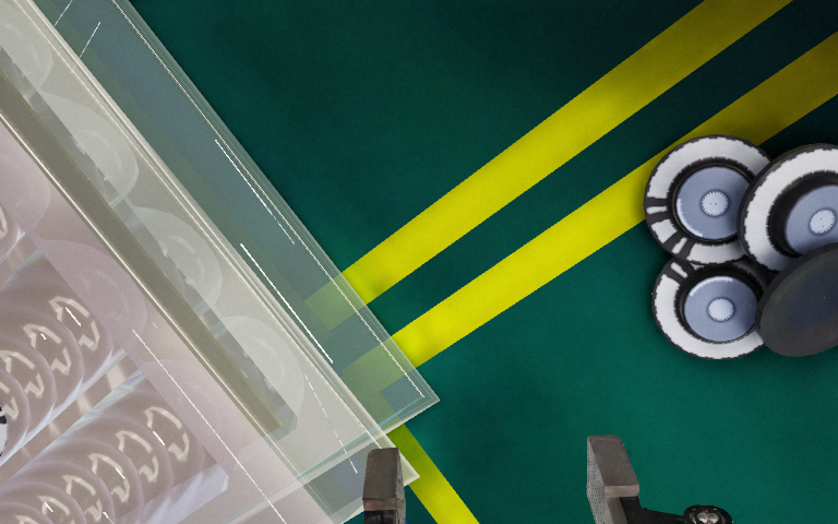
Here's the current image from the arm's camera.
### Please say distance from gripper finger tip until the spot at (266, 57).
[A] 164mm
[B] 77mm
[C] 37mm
A

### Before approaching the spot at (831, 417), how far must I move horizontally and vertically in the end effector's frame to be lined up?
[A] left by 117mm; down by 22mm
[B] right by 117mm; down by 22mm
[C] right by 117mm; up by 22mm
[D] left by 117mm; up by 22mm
B

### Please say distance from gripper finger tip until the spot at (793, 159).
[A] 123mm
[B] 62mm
A

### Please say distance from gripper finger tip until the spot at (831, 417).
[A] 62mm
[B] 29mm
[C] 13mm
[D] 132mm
D

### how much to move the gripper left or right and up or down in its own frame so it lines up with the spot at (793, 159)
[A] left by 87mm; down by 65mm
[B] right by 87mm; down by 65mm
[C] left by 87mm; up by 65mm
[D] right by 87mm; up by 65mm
D

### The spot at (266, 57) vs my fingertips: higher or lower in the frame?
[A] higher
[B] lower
A

